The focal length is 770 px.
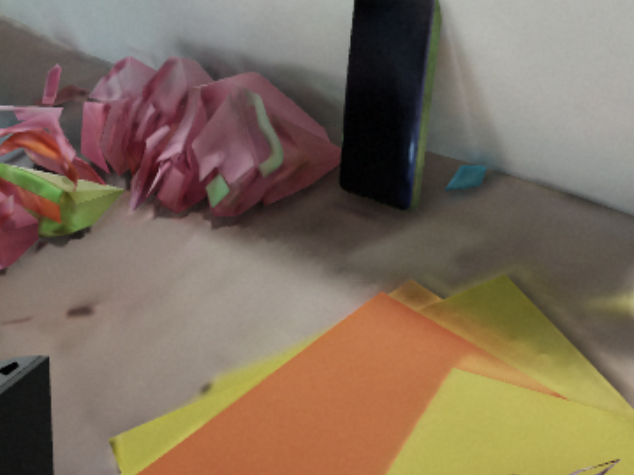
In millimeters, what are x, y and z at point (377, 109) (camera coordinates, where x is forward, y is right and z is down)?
(556, 45, -94)

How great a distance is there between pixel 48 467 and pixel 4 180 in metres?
0.592

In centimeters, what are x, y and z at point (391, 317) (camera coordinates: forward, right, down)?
(47.8, 4.7, 4.9)

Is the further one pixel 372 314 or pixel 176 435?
pixel 372 314

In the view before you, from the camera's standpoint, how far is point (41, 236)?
0.640 m

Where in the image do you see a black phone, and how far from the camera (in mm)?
(390, 13), 531 mm

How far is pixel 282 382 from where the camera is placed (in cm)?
45.6

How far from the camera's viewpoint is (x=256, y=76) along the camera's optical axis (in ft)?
2.263

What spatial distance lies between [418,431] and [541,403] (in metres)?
0.066

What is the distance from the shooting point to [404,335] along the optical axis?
464 mm

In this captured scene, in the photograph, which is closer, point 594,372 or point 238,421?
point 594,372

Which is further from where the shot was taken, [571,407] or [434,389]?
[434,389]

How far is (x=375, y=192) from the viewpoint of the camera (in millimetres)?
575

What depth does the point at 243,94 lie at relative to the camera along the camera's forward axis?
25.02 inches

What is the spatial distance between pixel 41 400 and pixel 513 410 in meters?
0.333

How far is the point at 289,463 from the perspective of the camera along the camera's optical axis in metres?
0.411

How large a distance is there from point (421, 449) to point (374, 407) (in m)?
0.040

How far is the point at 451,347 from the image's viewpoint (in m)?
0.448
